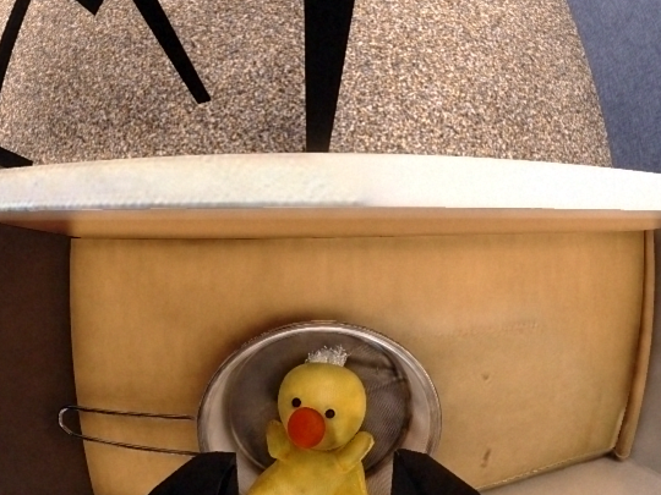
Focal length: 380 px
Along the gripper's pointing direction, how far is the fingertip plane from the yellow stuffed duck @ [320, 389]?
34 mm.
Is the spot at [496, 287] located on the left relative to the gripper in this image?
No.
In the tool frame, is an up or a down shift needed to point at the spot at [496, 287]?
Up.
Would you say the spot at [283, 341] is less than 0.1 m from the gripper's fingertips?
Yes.
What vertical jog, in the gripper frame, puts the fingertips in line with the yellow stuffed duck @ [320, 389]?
Up: 22 mm.
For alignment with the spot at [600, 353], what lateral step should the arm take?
Right: 166 mm.
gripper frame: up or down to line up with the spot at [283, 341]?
Up.
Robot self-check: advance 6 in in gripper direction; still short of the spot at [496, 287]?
No.
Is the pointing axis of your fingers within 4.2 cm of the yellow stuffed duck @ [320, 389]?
Yes.
